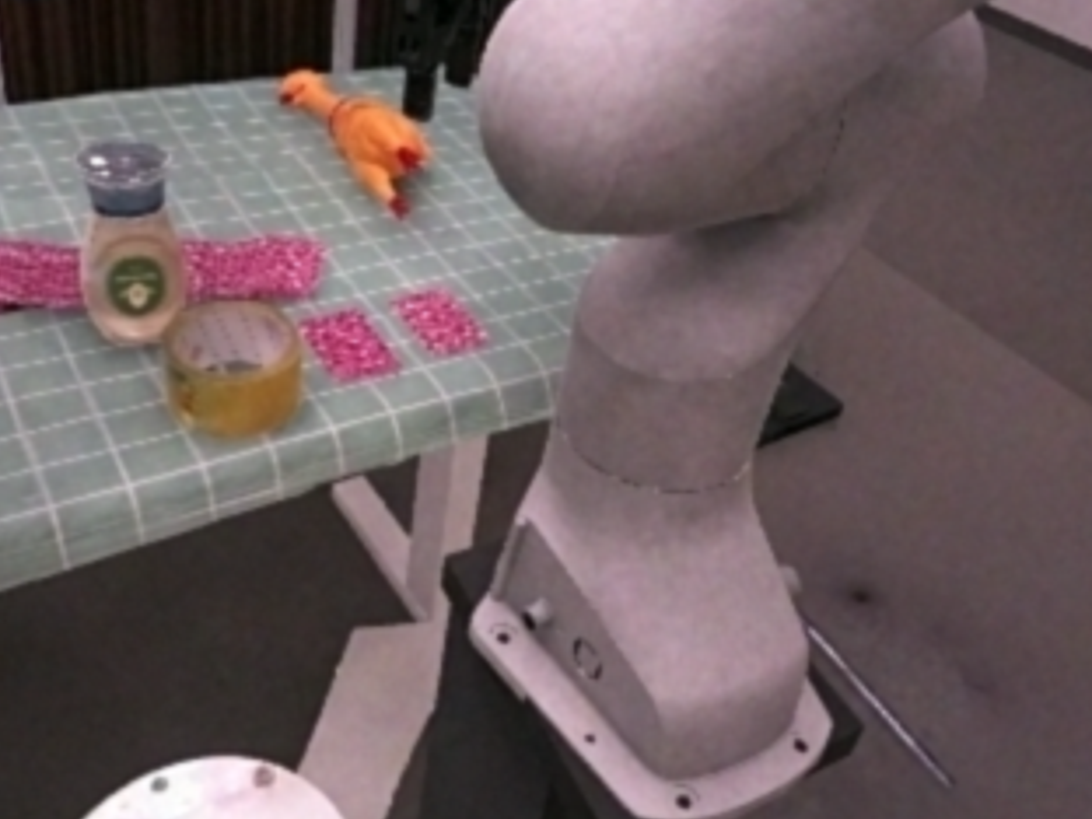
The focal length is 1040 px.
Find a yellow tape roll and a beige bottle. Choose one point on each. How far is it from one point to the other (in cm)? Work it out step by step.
Yellow tape roll: at (204, 334), depth ≈ 77.4 cm
Beige bottle: at (131, 253), depth ≈ 75.8 cm
Offset in the image plane ≈ 7.6 cm
Depth offset = 77.4 - 75.8 = 1.6 cm
Distance = √(offset in the image plane² + depth offset²) = √(7.6² + 1.6²) = 7.8 cm
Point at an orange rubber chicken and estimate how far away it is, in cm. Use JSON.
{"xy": [358, 124], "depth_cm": 105.8}
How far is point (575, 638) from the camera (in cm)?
56.3
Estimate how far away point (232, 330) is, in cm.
78.7
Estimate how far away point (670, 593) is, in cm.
53.2
